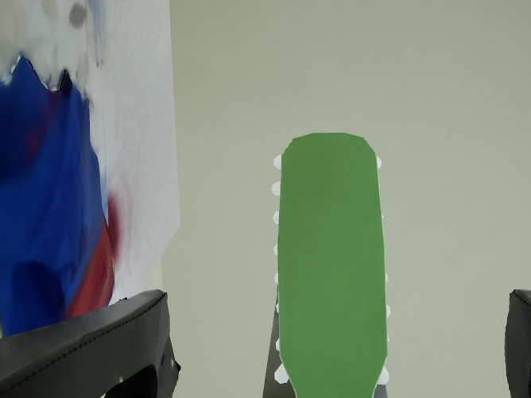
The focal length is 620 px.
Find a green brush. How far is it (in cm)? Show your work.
Position in the image: (315, 247)
Opposite edges: (278, 296), (386, 294)
Size in the image = sqrt((386 - 278)**2 + (296 - 294)**2) = 108 px
Physical size ~ 2.5 cm
Distance = focal length * physical size / size in the image = 620 * 2.5 / 108 = 14.4 cm
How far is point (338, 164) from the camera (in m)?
0.153
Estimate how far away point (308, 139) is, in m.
0.155
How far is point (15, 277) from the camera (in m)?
0.280
